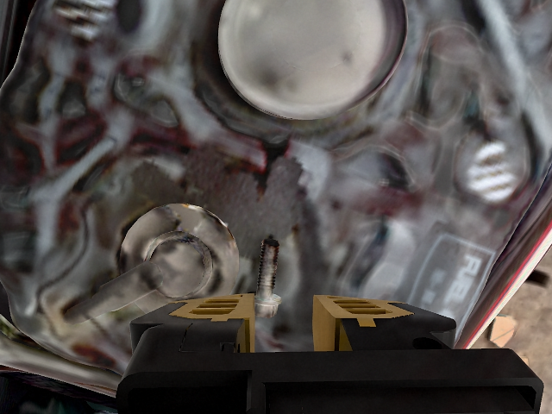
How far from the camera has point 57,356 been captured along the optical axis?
0.198 m

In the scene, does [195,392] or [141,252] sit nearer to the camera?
[195,392]

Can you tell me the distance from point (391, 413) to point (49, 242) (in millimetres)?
153

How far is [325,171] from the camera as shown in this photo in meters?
0.161

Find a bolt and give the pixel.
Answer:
(266, 309)

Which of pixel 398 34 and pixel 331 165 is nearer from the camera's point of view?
pixel 398 34

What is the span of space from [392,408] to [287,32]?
0.360 ft

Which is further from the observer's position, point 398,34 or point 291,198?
point 291,198

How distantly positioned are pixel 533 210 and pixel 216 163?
0.126 meters

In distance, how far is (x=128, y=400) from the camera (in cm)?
7.5

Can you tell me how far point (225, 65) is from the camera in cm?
13.9

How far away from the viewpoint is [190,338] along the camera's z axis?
8.3 cm

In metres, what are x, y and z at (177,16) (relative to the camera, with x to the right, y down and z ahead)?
(-0.033, -0.064, 0.148)

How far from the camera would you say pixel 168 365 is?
75mm

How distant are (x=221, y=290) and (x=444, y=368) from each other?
115 mm

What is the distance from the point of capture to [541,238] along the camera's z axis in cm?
19.1

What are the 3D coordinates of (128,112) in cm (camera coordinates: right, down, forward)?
(-5.2, -3.3, 15.4)

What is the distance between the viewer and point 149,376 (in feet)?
0.242
